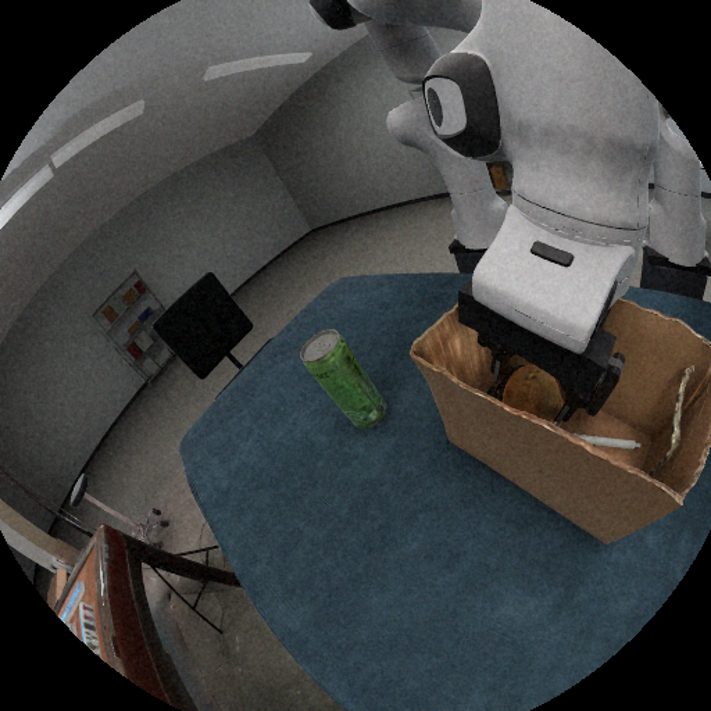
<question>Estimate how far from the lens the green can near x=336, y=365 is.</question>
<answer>About 30.6cm</answer>
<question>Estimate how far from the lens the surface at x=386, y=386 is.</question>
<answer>About 42.7cm</answer>
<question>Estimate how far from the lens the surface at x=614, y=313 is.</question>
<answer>About 15.1cm</answer>
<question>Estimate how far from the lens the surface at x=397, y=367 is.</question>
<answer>About 44.7cm</answer>
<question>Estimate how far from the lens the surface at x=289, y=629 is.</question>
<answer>About 19.7cm</answer>
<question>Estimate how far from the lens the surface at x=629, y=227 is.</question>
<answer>About 7.0cm</answer>
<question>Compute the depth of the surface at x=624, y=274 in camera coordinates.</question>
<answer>About 8.4cm</answer>
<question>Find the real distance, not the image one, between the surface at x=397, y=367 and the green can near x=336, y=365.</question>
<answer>About 16.8cm</answer>
